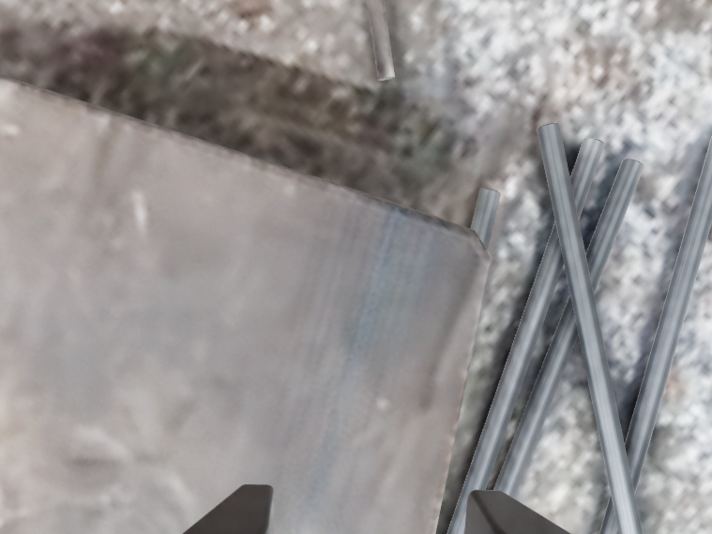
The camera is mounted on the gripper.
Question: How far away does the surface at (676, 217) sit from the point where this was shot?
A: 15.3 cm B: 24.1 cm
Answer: B

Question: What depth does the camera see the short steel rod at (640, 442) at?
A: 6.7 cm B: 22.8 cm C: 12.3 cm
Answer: B

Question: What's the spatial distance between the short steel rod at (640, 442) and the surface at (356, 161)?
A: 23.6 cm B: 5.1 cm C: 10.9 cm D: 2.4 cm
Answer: C

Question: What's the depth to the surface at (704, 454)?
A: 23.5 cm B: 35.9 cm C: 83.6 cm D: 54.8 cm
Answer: A

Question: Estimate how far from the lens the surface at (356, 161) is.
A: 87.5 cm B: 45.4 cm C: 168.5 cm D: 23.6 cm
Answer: D

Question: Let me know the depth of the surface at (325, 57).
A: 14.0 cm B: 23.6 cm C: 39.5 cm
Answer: B

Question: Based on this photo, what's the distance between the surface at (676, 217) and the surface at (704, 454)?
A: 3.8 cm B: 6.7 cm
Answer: B

